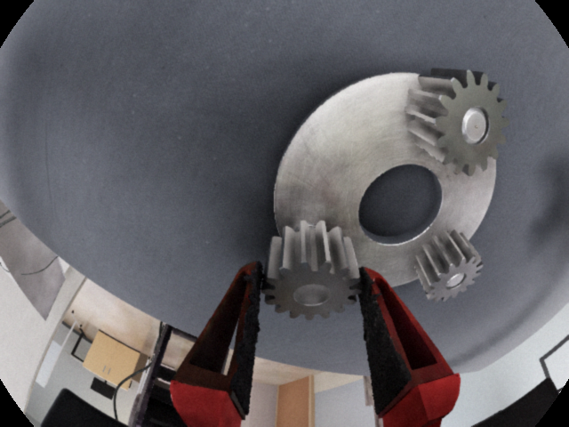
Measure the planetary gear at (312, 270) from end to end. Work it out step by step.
Real size ≈ 3.8 cm
Endpoints: (264, 270), (358, 270)
Size in pixels = 358 − 264 = 94 px
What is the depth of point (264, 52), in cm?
7.9
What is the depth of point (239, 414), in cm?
4.5
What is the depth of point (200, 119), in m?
0.097
